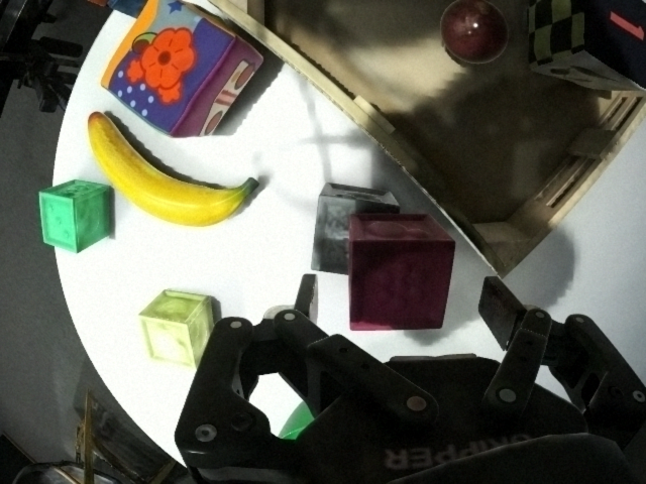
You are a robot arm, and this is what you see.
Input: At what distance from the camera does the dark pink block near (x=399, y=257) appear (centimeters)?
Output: 16.4 centimeters
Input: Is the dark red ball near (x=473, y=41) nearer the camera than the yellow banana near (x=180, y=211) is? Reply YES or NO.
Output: YES
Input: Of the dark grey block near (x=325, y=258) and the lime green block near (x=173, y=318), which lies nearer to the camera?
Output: the dark grey block
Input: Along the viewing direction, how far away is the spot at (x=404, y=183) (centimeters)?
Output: 25.4 centimeters
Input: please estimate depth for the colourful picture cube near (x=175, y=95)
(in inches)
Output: 6.7 inches
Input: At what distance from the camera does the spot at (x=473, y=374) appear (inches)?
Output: 3.4 inches
